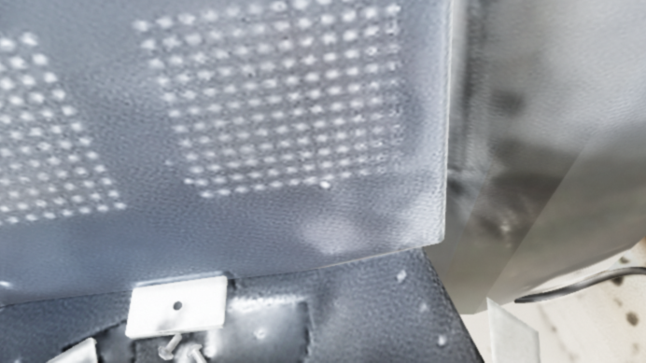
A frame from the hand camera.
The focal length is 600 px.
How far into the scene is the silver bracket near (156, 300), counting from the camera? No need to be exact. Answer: About 9 inches
